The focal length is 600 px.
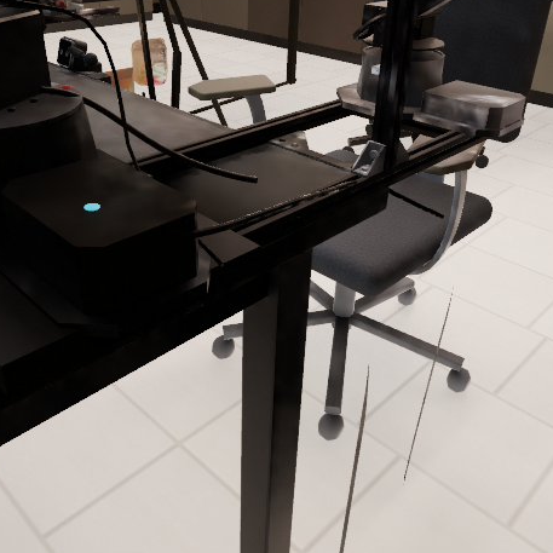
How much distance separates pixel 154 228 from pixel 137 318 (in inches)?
2.06

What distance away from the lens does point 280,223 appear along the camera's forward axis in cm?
49.4

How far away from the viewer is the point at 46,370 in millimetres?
326

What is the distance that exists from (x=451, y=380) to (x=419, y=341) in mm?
113

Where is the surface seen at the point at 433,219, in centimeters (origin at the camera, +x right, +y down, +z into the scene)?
(32.5, -11.9, 125.3)

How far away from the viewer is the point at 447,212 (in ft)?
4.21

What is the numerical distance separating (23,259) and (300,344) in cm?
33.8

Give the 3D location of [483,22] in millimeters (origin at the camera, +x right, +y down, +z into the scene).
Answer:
(444, -546, 1274)

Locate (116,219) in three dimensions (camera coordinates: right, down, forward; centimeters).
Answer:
(-9.1, -3.2, 33.8)

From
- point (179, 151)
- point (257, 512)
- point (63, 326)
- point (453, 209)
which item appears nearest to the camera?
point (63, 326)

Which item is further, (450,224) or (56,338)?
(450,224)

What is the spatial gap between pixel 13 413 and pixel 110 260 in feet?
0.56

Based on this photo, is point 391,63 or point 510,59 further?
point 510,59

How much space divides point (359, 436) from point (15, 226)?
414mm

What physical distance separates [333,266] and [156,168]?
58.2 cm

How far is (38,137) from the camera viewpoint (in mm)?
394

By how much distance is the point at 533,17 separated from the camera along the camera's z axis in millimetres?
1206

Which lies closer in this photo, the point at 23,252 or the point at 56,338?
the point at 56,338

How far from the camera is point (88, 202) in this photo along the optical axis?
35.5cm

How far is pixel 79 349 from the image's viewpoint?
33.7cm

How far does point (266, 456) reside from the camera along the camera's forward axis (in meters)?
0.70

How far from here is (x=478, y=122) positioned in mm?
681

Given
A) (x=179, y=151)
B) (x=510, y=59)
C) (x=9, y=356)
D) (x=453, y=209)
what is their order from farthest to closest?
(x=510, y=59), (x=453, y=209), (x=179, y=151), (x=9, y=356)
